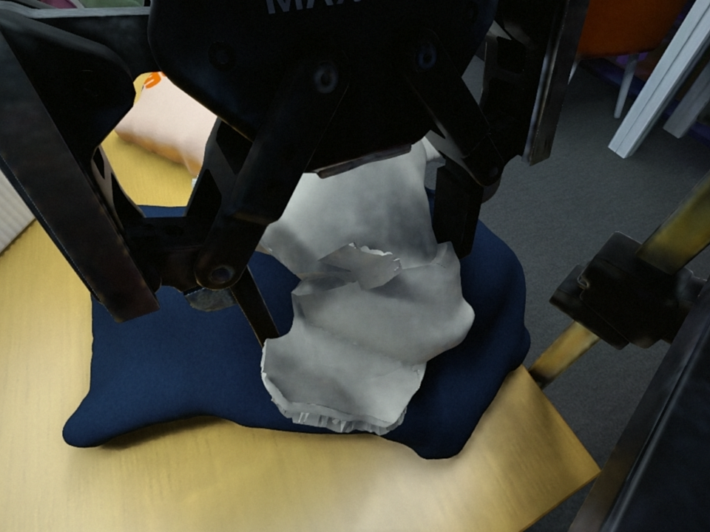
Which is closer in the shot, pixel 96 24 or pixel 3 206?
pixel 96 24

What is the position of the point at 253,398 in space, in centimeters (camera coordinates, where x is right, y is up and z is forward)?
(-4.8, -6.5, 18.8)

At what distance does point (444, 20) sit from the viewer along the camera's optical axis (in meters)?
0.089

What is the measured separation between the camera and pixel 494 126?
0.443 ft

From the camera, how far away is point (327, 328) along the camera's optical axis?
149 mm

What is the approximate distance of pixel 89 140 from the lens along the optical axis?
7.2 centimetres

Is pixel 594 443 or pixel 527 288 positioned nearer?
pixel 594 443

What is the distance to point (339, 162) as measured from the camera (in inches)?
4.00

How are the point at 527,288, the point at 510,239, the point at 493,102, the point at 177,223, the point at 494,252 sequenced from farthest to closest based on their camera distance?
the point at 510,239 → the point at 527,288 → the point at 494,252 → the point at 493,102 → the point at 177,223

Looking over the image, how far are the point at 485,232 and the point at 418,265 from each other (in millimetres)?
84

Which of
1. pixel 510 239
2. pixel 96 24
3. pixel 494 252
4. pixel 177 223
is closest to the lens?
pixel 96 24

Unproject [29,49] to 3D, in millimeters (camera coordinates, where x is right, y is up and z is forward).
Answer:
(-48, 33, 62)

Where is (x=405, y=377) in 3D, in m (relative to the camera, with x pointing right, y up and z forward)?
(0.024, -0.050, 0.163)

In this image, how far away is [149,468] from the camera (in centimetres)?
23.0

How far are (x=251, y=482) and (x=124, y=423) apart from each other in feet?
0.249

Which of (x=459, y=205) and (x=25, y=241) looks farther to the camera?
(x=25, y=241)

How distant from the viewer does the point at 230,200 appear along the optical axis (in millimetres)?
92

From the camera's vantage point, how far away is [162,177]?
387mm

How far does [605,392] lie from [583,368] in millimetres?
79

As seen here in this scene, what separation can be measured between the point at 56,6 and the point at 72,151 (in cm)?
70.2

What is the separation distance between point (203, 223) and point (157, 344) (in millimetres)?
139

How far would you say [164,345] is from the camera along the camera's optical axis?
8.55 inches
